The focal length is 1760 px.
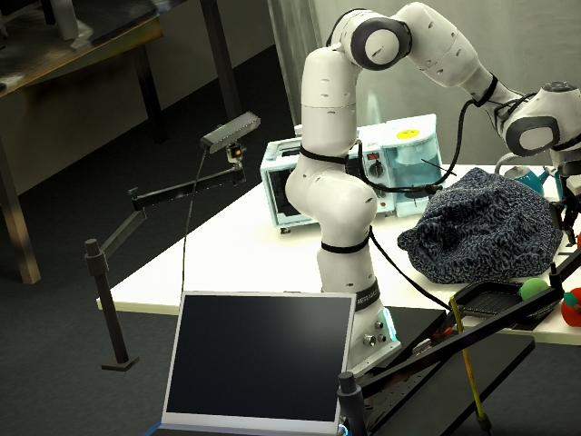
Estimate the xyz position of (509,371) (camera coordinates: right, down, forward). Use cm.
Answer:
(44.4, 31.0, 355.9)

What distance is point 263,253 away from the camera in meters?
4.479

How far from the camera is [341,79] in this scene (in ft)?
11.316

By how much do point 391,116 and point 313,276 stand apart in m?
1.255

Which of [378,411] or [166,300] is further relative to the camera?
[166,300]

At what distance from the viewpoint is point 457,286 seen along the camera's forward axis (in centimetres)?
403.1

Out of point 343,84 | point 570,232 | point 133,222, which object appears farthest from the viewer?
point 133,222

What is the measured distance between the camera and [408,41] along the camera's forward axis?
3.440 m

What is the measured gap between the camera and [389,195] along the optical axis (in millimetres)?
4478

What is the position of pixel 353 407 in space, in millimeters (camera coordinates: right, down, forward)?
(111, 332, 3084)

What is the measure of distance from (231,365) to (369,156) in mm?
1256

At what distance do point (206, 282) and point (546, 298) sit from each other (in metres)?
1.284

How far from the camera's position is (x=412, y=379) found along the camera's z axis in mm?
3563

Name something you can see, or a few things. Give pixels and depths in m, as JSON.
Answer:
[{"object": "dark blue grey cloth", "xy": [490, 215], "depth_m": 4.046}]

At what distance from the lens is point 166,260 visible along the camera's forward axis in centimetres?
458.4

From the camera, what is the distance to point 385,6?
5278 mm

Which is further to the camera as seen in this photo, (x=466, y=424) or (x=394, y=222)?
(x=466, y=424)

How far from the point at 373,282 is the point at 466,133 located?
1776 millimetres
